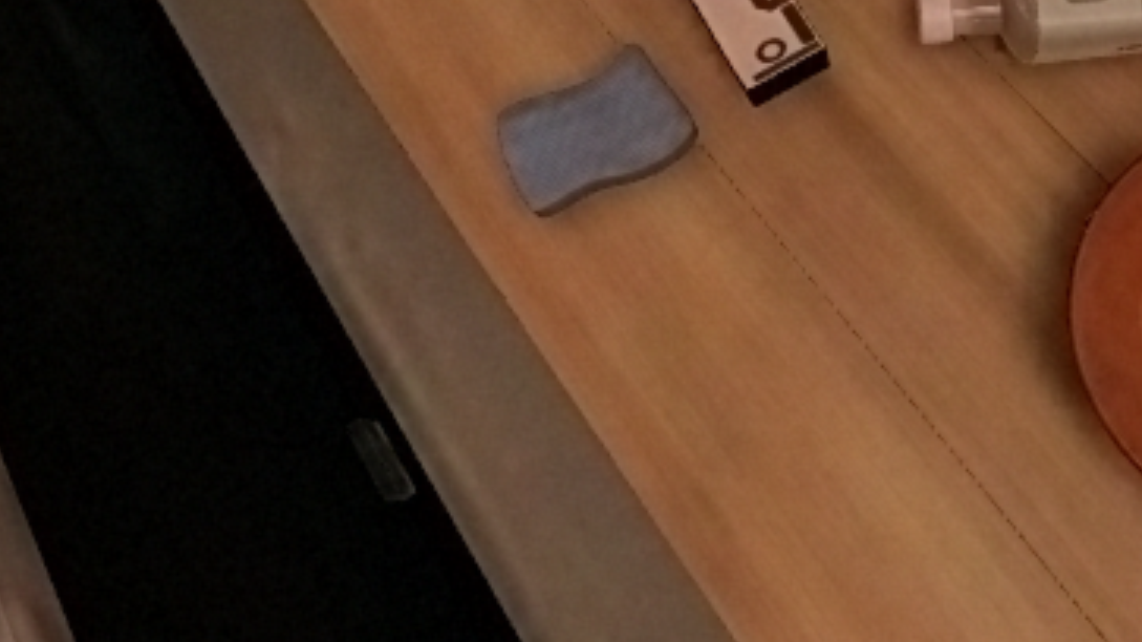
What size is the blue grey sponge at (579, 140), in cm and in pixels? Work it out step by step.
Actual size ≈ 10.7 cm
Edges: (511, 176), (672, 93)
Size in the image = √((672 − 511)² + (176 − 93)²) = 181 px
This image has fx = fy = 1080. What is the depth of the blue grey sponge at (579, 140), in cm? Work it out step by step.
Distance from the camera = focal length × actual size ÷ size in the image = 1080 × 10.7 ÷ 181 = 63.8 cm
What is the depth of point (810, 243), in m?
0.607
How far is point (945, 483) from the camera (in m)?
0.554
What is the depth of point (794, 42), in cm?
60.7
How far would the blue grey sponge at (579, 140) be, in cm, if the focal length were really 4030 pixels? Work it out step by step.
Distance from the camera = focal length × actual size ÷ size in the image = 4030 × 10.7 ÷ 181 = 238.2 cm
